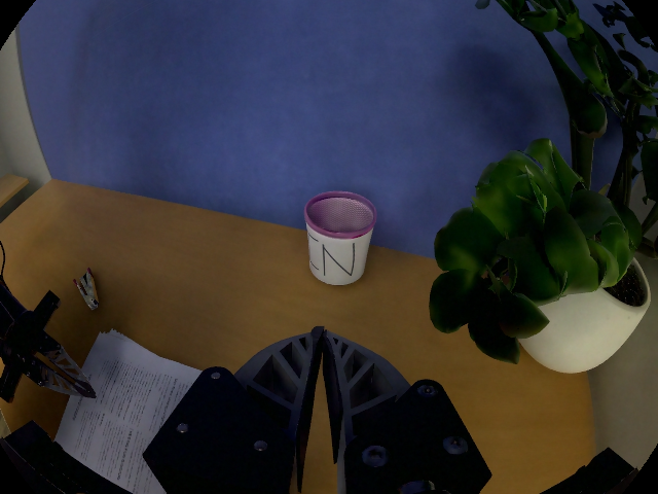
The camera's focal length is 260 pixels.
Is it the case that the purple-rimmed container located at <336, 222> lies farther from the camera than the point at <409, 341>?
yes
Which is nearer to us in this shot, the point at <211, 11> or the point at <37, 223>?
the point at <211, 11>
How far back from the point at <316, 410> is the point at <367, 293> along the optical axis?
11.4cm
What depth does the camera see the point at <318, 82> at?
28.2cm
